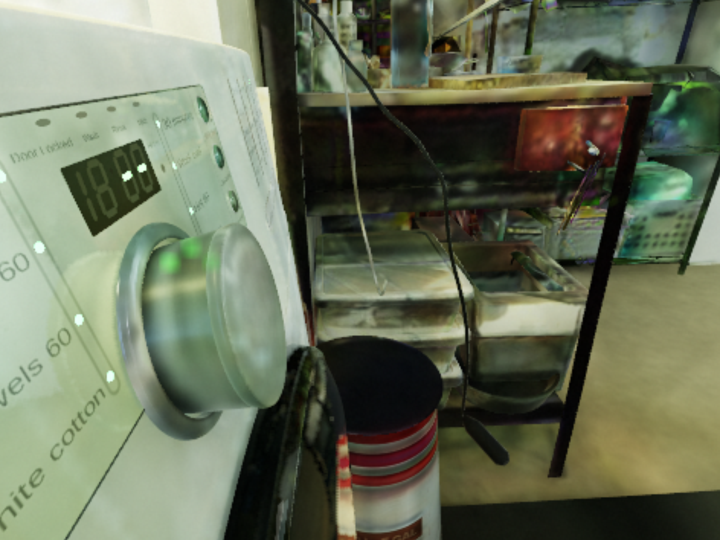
Input: What depth would a depth sensor at the camera report for the washing machine dial knob near (237, 337), in cm? Just the number.
Output: 10.0
Input: What distance separates the surface at (545, 360) from the camera, in cm? Just the number.
Output: 108.5
Input: From the camera, how far is the surface at (11, 23), in cm? Just the number.
Output: 8.1
Input: The surface at (559, 282) and the surface at (63, 98): which of them is farther from the lens?
Output: surface at (559, 282)
Input: The surface at (546, 376) or the surface at (234, 461), which one's closer?
Output: surface at (234, 461)
Input: Range to the surface at (417, 226), in cm? Just the number.
Output: 173.0
Input: Can you estimate how far the washing machine dial knob near (237, 337) is from the surface at (559, 282), in cm? Just the number.
Output: 115.3
